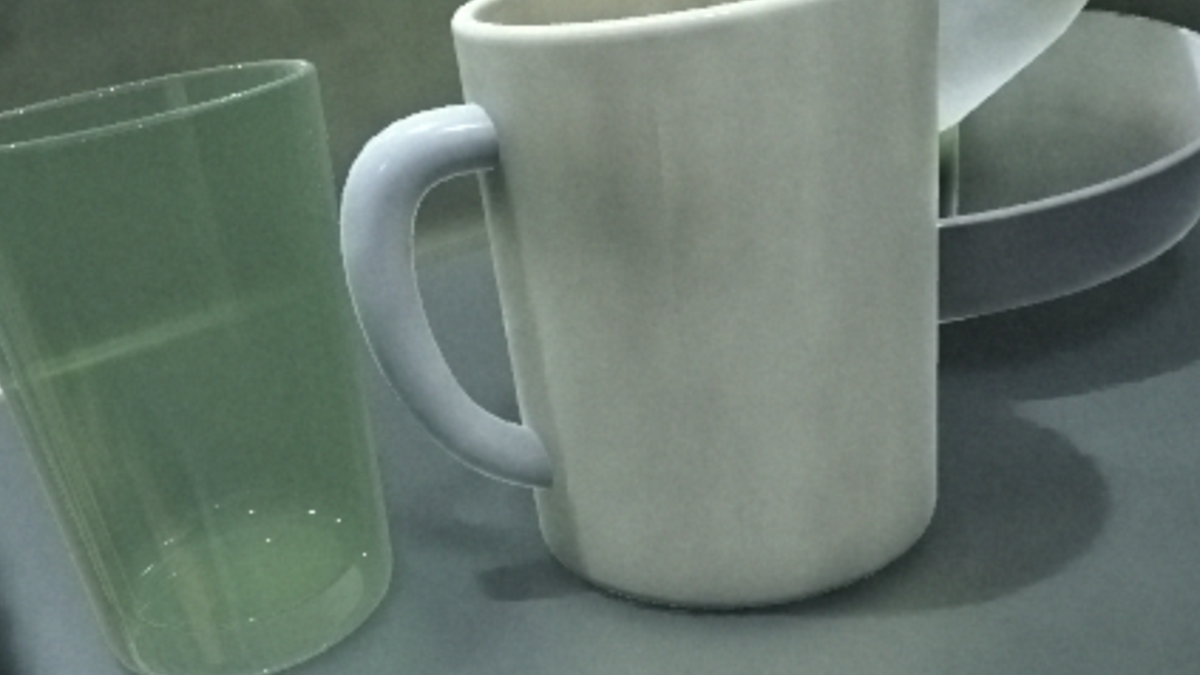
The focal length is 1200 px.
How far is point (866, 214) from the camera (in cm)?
18.4
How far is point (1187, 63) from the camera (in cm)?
32.2
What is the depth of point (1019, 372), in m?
0.27
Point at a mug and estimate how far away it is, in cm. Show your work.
Location: (685, 412)
Edges: (346, 268), (939, 268)
Size in pixels = 939 - 346 = 593 px
Physical size: about 9.8 cm
Depth = focal length * physical size / size in pixels = 1200 * 9.8 / 593 = 19.8 cm
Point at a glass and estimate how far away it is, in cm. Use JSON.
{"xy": [109, 214], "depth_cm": 17.4}
